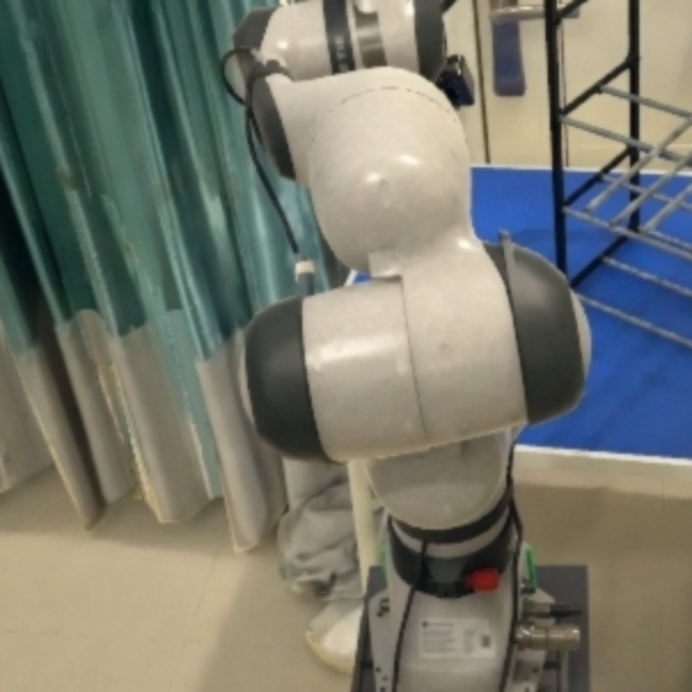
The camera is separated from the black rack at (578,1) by 1.55m.
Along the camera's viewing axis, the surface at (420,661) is 1.29m out.
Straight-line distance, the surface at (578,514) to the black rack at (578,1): 1.19m.
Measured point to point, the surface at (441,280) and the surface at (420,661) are 0.56m apart.
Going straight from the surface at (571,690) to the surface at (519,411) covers 0.60m.
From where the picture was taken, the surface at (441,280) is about 0.84m away.
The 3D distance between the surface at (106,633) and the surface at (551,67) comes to 1.36m.
